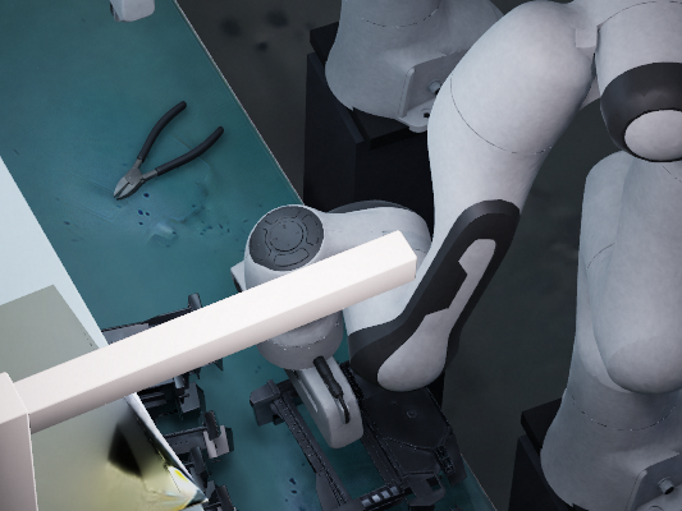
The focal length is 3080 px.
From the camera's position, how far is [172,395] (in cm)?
310.2

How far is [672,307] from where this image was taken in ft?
9.166

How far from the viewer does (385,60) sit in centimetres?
335.8

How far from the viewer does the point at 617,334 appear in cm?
281.2

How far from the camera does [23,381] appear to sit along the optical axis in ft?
7.208

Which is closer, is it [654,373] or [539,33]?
[539,33]

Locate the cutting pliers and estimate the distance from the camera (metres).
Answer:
(129, 185), 3.363 metres

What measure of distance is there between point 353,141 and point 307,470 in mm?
441

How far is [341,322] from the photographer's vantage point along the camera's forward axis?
2.936 meters

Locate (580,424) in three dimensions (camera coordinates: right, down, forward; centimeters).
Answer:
(23.7, 16.8, 304.7)

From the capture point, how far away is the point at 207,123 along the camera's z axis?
3.429 m

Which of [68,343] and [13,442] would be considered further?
[68,343]

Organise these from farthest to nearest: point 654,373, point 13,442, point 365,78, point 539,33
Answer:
1. point 365,78
2. point 654,373
3. point 539,33
4. point 13,442

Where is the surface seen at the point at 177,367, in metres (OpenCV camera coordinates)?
(-0.119, 0.081, 2.228)

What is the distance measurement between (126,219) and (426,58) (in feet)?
1.222

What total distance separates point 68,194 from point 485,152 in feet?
2.665

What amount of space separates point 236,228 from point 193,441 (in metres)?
0.392

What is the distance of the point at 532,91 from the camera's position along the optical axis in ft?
8.579
